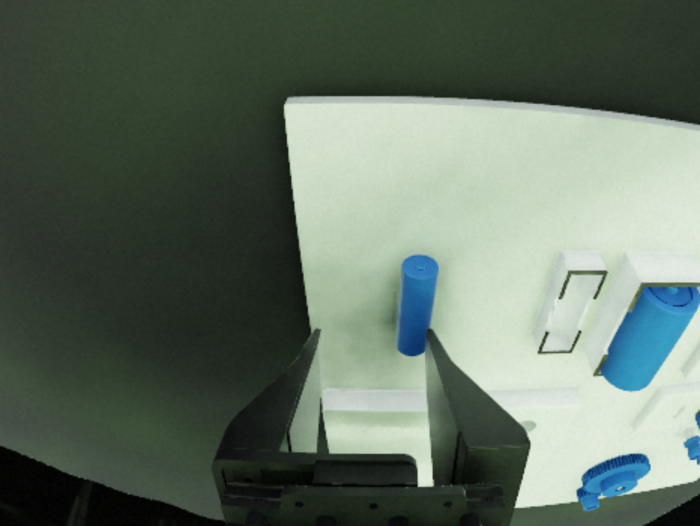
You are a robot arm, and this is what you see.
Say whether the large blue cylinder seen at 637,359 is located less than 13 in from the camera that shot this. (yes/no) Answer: Yes
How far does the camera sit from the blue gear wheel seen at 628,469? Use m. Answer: About 0.323 m
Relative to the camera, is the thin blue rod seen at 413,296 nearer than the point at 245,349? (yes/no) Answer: Yes
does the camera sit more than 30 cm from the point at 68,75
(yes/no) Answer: No
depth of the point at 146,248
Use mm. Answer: About 209 mm
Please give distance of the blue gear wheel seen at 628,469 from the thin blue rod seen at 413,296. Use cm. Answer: About 29.0 cm
